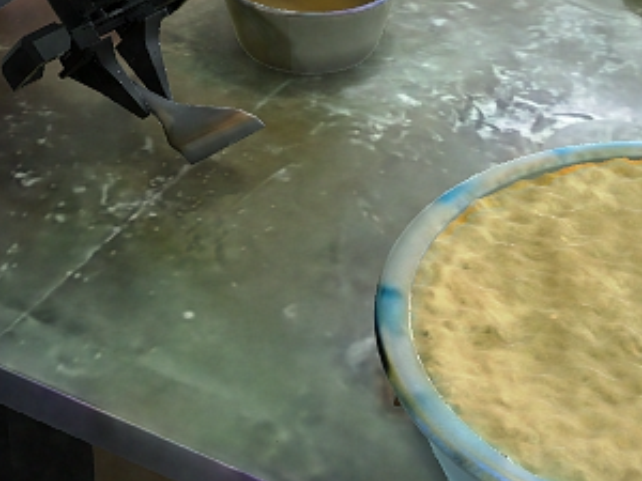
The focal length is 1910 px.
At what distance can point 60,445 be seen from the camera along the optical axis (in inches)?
86.37

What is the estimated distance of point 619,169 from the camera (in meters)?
1.43

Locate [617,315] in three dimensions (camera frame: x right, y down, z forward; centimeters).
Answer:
(20.1, 5.1, 128.8)

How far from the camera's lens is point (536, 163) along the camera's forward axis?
142.1 centimetres

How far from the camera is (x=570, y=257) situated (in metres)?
1.33

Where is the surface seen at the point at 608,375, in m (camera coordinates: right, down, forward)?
(0.188, 0.088, 1.242)

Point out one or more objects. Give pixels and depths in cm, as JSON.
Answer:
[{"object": "dark grey utensil", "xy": [180, 125], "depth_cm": 158.0}]

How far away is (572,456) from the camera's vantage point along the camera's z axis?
3.843 feet

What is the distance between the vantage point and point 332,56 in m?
1.73

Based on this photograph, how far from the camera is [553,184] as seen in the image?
1.41 m

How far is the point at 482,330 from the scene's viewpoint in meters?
1.27
